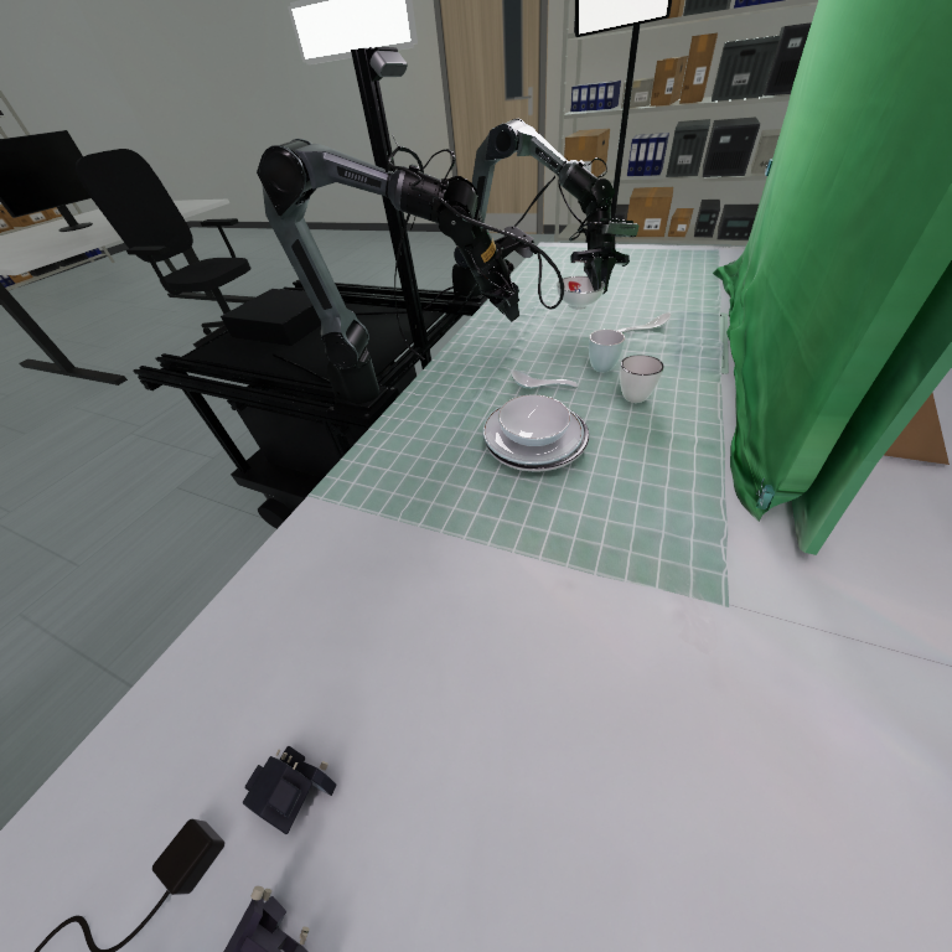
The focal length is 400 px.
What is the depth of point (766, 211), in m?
0.939
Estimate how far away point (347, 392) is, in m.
0.861
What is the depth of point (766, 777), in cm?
38.0
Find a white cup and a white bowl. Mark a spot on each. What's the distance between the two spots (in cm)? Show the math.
White cup: pixel (645, 382), depth ~ 74.7 cm
White bowl: pixel (578, 296), depth ~ 93.8 cm
Offset in the image plane ~ 25.4 cm
Depth offset = 93.8 - 74.7 = 19.1 cm
Distance = sqrt(offset in the image plane**2 + depth offset**2) = sqrt(25.4**2 + 19.1**2) = 31.8 cm
